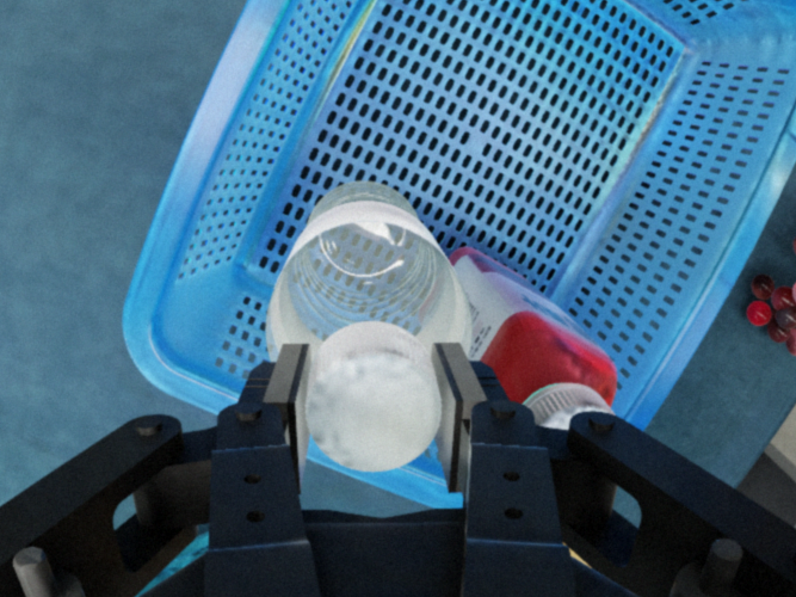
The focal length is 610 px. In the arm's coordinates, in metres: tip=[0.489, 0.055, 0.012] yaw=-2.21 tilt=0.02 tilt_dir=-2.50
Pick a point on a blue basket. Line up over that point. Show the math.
Blue basket: at (790, 38)
Where the gripper would land: (363, 305)
Error right in the picture: about 0.233 m
Error up in the picture: about 0.132 m
Picture right, in the arm's axes = (cos(yaw), sin(yaw)) = (cos(-2.21), sin(-2.21)) = (-0.597, -0.803)
Picture up, in the arm's axes = (-sin(yaw), cos(yaw)) = (0.803, -0.597)
Move = error right * picture right + error up * picture up = 0.233 * (-0.597, -0.803) + 0.132 * (0.803, -0.597) = (-0.033, -0.266) m
Goal = tip + move = (0.489, 0.055) + (-0.033, -0.266) = (0.456, -0.211) m
Length of the move = sqrt((-0.033)^2 + (-0.266)^2) = 0.268 m
Lined up before moving (within 0.02 m)? 0.268 >= 0.02, so no
